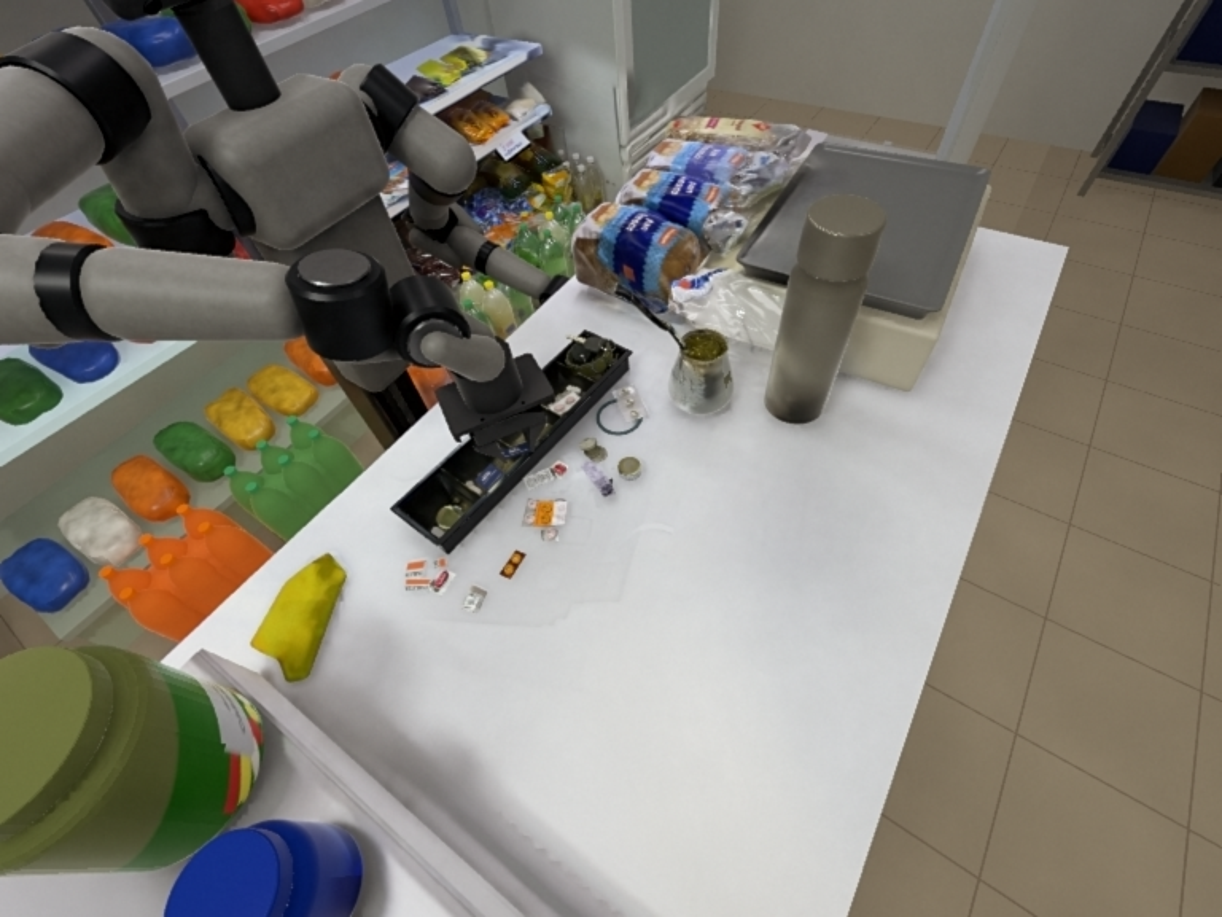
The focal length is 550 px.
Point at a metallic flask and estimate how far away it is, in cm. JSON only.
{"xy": [829, 295], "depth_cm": 51.3}
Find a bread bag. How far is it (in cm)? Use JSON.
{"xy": [664, 258], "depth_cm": 72.7}
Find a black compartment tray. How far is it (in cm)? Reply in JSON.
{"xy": [431, 497], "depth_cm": 63.1}
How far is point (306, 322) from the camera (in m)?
0.374
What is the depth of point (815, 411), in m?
0.647
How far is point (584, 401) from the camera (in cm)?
68.5
